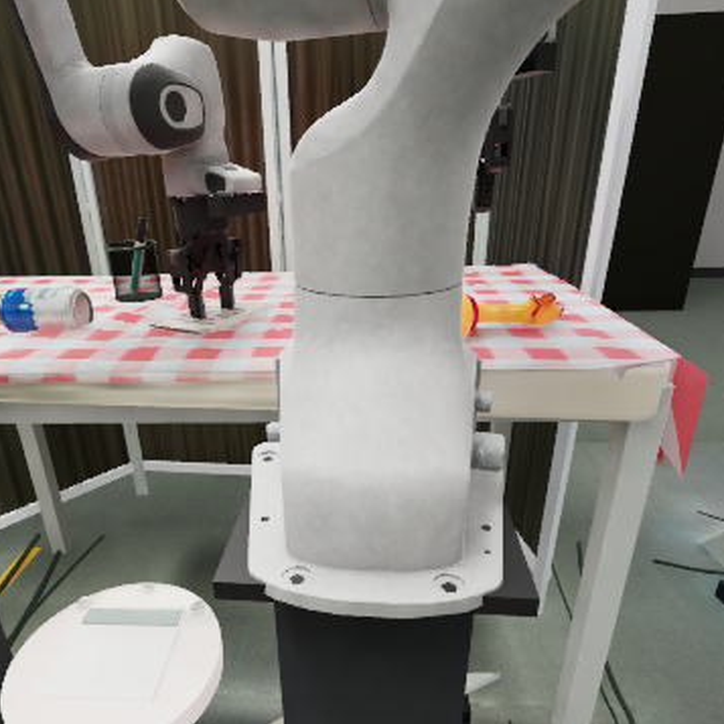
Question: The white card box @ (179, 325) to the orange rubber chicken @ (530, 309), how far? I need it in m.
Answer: Just about 0.476 meters.

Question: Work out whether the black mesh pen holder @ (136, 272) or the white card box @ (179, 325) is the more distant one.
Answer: Probably the black mesh pen holder.

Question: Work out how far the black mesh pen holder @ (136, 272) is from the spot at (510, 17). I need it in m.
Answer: Straight line: 0.791 meters.

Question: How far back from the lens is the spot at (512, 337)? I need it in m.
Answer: Looks like 0.719 meters.

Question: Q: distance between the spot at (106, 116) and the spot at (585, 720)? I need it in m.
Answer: Somewhere around 1.056 meters.

